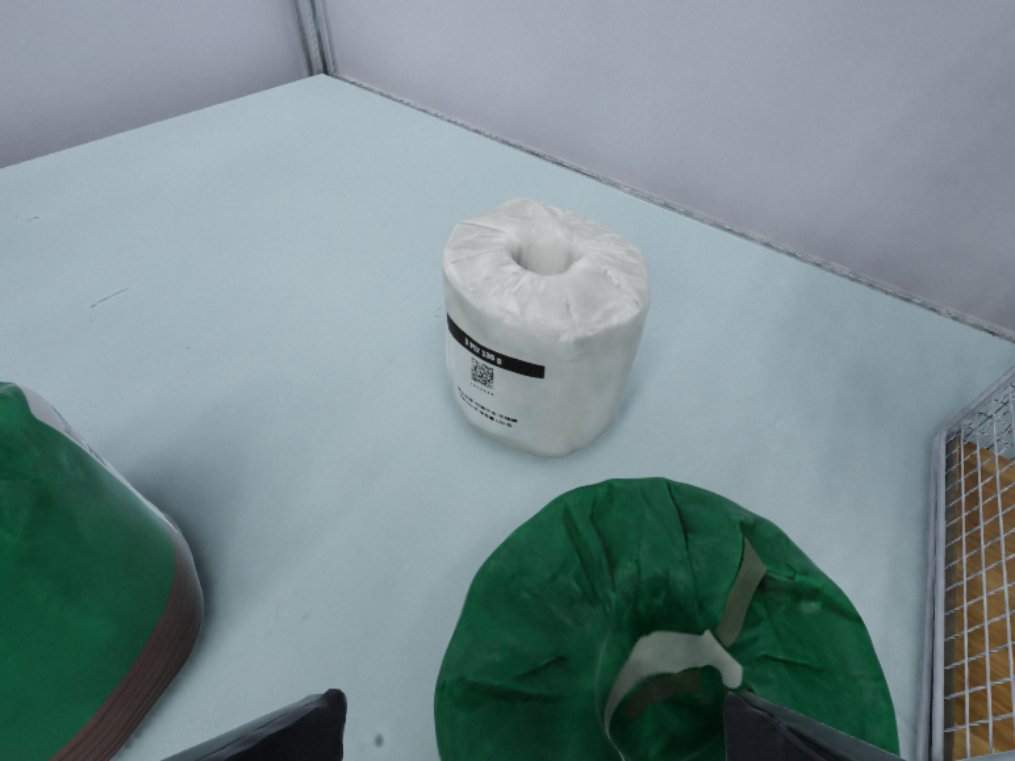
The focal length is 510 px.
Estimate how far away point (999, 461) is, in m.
0.31
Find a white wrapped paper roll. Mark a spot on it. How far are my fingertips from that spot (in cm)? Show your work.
Where the fingertips would meet: at (531, 685), depth ≈ 8.9 cm
White wrapped paper roll: at (589, 285), depth ≈ 24.0 cm
Forward = object depth − fingertip depth = 24.0 − 8.9 = 15.1 cm
Right of the fingertips ≈ 2.6 cm
Down from the fingertips ≈ -7.9 cm
Distance = √(forward² + right² + down²) = √(15.1² + 2.6² + (-7.9)²) = 17.2 cm
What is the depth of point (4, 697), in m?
0.14
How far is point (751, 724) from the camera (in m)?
0.08
